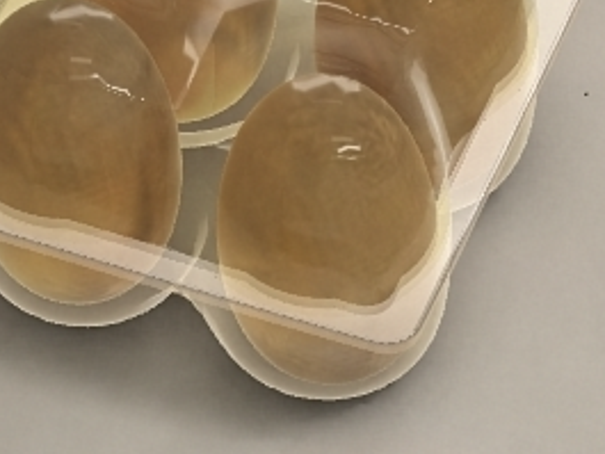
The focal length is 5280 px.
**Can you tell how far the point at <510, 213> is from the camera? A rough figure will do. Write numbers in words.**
One hundred centimetres

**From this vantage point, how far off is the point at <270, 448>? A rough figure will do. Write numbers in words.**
Ninety-six centimetres

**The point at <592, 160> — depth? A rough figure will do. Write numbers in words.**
One hundred one centimetres

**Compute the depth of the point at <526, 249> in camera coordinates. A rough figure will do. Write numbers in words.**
Ninety-nine centimetres

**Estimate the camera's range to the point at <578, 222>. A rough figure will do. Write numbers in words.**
One hundred centimetres

